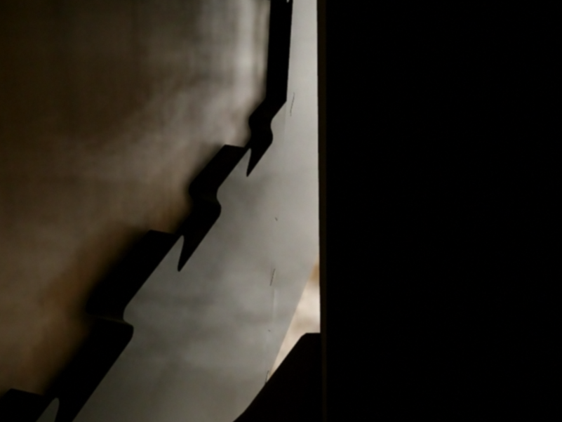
d_depth(pixel <158, 356>, pixel <12, 295>) - 0.103 m
d_depth(pixel <221, 325>, pixel <50, 368>) - 0.178 m
d_depth(pixel <302, 1>, pixel <440, 375>) - 0.488 m
camera range to pixel <256, 107> - 0.517 m
